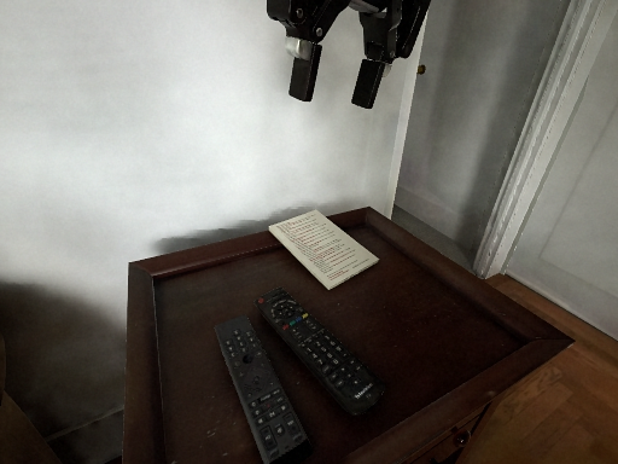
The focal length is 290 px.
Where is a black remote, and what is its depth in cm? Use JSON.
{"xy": [355, 388], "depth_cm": 31.5}
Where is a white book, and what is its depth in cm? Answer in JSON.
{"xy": [337, 257], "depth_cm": 53.6}
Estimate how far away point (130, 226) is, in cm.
57.2
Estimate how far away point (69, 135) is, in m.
0.464
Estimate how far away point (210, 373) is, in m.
0.353
